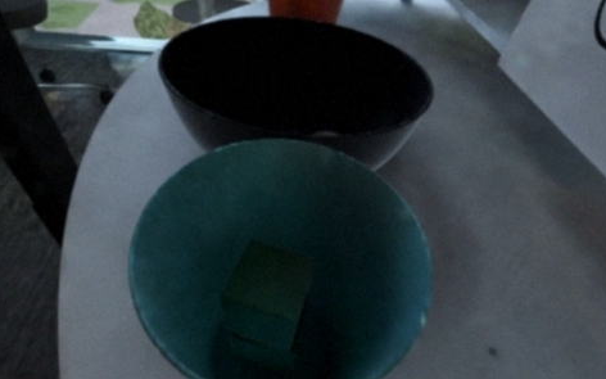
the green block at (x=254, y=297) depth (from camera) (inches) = 4.0
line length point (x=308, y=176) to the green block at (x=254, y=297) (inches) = 1.8
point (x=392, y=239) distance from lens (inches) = 4.1
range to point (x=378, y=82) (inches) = 10.2
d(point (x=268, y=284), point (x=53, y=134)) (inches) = 20.9
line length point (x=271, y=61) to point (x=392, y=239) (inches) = 8.8
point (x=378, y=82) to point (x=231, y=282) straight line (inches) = 8.3
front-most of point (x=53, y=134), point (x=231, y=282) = point (x=231, y=282)
